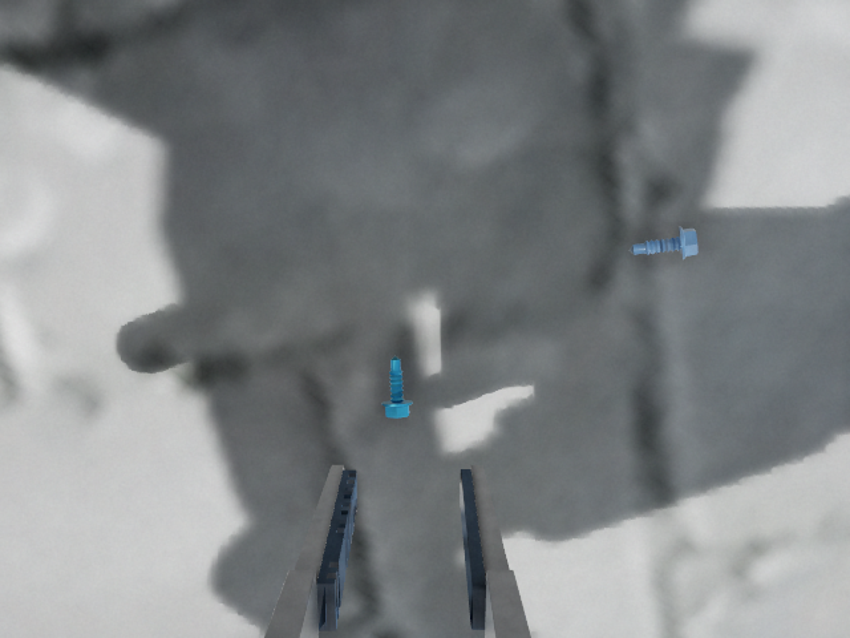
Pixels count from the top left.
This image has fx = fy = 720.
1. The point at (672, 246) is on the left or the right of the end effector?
right
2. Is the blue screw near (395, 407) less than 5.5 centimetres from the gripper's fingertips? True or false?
true
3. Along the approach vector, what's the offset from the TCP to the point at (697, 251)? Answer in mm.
37 millimetres
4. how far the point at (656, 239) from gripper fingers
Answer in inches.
4.4 inches
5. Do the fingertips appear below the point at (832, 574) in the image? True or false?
false
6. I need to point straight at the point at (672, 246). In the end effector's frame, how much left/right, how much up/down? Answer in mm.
right: 84 millimetres, then up: 63 millimetres
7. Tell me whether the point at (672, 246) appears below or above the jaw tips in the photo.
above
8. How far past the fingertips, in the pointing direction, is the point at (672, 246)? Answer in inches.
1.5 inches
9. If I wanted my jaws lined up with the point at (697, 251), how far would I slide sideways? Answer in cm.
right: 9.1 centimetres
